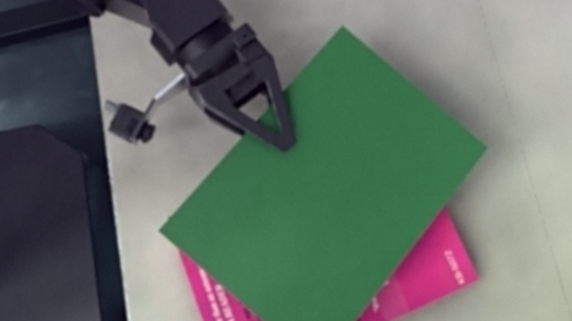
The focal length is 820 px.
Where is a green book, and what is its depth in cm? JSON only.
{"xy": [338, 185], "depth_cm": 69.0}
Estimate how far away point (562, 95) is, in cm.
84.8
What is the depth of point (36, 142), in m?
1.291
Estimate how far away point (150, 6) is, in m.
0.680
